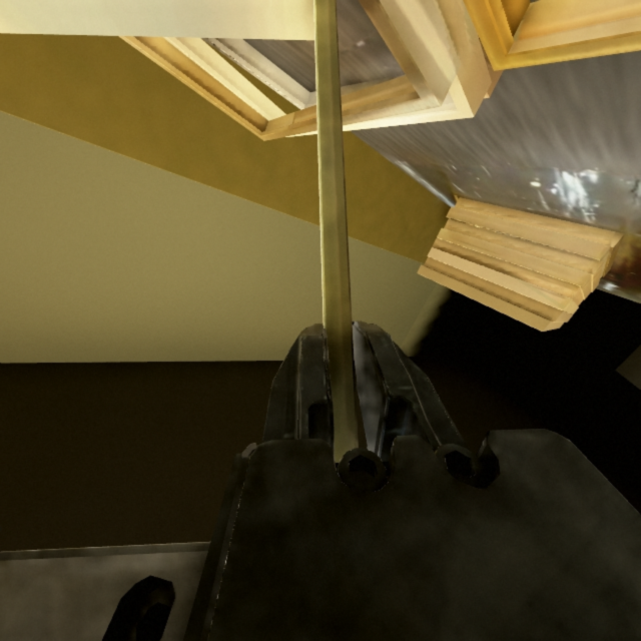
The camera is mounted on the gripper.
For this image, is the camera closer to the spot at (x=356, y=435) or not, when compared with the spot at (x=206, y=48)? yep
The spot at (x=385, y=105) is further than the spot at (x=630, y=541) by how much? 17.4 centimetres
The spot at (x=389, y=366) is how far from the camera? 6.2 centimetres
